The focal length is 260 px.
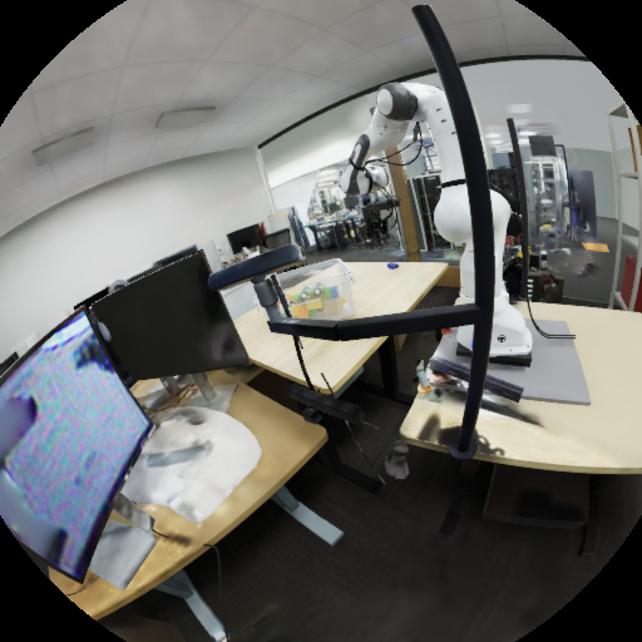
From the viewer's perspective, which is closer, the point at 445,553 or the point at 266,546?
the point at 445,553

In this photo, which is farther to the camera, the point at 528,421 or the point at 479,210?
the point at 528,421

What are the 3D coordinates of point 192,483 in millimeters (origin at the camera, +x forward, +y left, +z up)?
(527, 337, -426)

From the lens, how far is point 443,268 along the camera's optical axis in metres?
1.039

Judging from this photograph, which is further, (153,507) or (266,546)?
(266,546)

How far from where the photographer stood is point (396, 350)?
2.116m

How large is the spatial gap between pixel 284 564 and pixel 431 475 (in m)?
0.838

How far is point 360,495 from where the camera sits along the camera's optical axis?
107.3 cm

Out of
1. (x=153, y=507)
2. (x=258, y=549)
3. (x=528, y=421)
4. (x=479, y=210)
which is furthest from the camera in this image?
(x=258, y=549)

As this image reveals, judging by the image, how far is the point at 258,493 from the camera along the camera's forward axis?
0.501 meters

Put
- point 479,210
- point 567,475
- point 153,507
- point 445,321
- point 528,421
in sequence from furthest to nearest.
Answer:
point 567,475
point 153,507
point 528,421
point 445,321
point 479,210

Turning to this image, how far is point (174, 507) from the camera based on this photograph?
1.527 ft

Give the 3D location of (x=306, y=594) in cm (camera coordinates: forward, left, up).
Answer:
(64.1, 6.0, -114.6)

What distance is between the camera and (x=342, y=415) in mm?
377

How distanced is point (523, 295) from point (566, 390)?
1.747 feet

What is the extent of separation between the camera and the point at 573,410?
35.4cm

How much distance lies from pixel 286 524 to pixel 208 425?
0.748m

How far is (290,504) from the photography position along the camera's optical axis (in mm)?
1005

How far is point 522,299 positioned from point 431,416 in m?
0.693

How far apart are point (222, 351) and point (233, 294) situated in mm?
707

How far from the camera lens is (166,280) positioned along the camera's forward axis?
601 millimetres

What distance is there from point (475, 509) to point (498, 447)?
826 mm

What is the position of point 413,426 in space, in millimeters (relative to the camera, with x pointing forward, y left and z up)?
(501, -198, -228)
